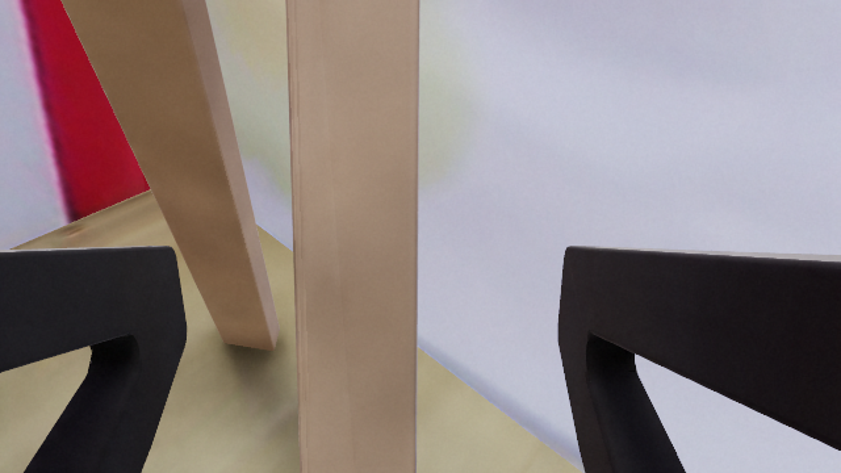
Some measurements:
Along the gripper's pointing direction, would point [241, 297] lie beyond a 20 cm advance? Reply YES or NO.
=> NO
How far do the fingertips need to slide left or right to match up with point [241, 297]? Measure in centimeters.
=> 5.5 cm left
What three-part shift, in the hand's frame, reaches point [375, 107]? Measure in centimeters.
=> 0.0 cm right, then 2.4 cm up, then 1.0 cm forward
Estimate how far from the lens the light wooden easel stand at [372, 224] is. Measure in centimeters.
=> roughly 9.3 cm
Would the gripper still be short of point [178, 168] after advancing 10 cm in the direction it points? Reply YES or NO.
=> NO
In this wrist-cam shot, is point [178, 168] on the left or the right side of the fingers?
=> left
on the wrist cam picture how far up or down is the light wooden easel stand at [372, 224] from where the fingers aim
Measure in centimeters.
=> 0.7 cm up
